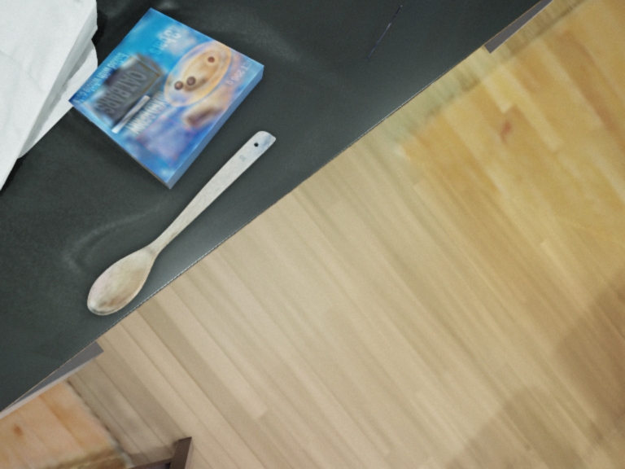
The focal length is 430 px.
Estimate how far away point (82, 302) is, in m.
0.518
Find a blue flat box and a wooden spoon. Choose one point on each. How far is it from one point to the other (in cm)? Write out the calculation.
Blue flat box: at (156, 111), depth ≈ 52.1 cm
Wooden spoon: at (109, 300), depth ≈ 51.4 cm
Difference in the image plane ≈ 23.3 cm
Depth difference = 52.1 − 51.4 = 0.7 cm
Distance = √(difference in the image plane² + depth difference²) = √(23.3² + 0.7²) = 23.3 cm
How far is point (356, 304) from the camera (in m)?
1.357
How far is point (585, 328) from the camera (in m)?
1.504
